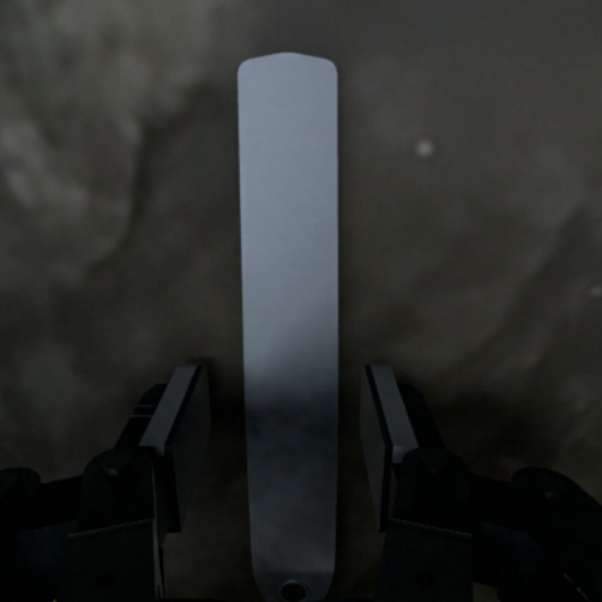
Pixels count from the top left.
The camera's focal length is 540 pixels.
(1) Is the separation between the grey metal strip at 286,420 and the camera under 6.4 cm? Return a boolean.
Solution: False
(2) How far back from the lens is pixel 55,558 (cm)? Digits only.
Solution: 9.5
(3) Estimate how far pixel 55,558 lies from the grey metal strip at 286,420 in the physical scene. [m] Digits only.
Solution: 0.068
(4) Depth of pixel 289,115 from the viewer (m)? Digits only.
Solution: 0.119
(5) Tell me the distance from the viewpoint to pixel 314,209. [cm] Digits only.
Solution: 12.7
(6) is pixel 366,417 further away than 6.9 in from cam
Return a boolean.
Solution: False
